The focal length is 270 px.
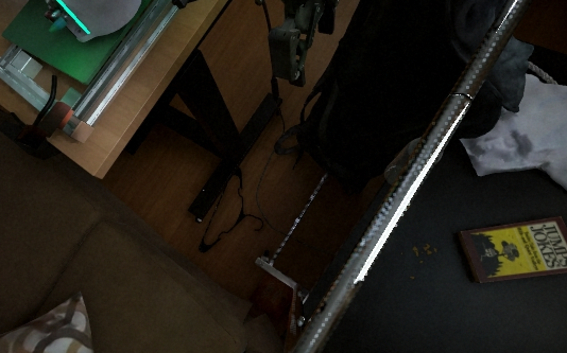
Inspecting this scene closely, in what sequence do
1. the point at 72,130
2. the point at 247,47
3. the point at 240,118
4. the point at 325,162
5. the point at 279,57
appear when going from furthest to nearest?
1. the point at 247,47
2. the point at 240,118
3. the point at 325,162
4. the point at 72,130
5. the point at 279,57

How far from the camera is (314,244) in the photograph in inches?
43.68

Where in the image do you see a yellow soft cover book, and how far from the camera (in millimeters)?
(528, 243), 643 millimeters

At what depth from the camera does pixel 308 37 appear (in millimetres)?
324

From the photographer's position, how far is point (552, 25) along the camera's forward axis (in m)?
1.35

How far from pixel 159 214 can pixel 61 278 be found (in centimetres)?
51.5

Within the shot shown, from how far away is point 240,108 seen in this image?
51.73 inches

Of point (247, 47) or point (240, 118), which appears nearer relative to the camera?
point (240, 118)

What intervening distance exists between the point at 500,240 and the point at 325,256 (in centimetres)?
56.3

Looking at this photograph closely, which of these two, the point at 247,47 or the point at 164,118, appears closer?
the point at 164,118

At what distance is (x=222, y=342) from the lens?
608mm

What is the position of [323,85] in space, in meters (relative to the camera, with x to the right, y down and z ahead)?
(0.119, -0.318, 1.013)

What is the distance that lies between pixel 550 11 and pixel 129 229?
1855 mm

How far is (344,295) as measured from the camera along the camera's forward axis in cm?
24.8

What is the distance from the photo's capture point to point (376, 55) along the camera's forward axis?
0.69m

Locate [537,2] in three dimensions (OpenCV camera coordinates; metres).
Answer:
(1.012, -0.712, 1.386)

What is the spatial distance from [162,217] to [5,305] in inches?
24.29

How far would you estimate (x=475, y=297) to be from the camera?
0.63 meters
